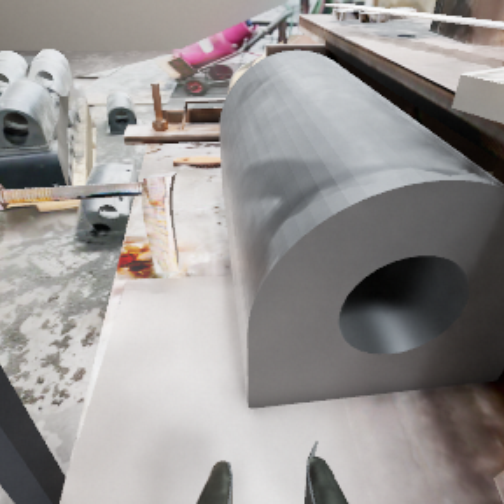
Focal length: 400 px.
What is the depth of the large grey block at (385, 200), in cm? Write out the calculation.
Physical size ~ 20.3 cm
Opposite edges: (373, 89), (408, 389)
Size in the image = sqrt((408 - 373)**2 + (389 - 89)**2) = 302 px
Distance = focal length * physical size / size in the image = 400 * 20.3 / 302 = 26.9 cm
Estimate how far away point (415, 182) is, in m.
0.168
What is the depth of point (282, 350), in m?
0.219
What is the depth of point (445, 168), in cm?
17.9
